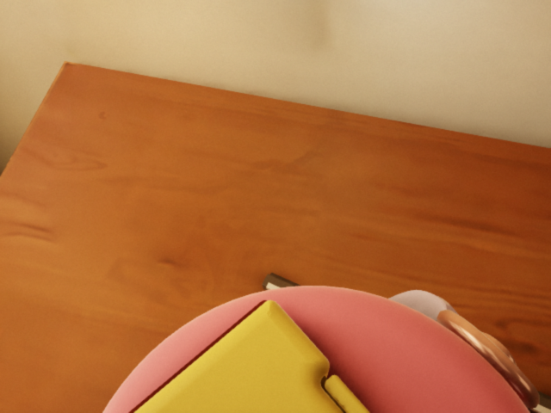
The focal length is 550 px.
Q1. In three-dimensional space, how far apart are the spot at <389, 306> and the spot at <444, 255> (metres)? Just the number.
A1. 0.344

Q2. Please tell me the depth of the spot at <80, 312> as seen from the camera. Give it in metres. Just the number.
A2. 0.402

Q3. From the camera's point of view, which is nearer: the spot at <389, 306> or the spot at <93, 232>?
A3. spot at <389, 306>

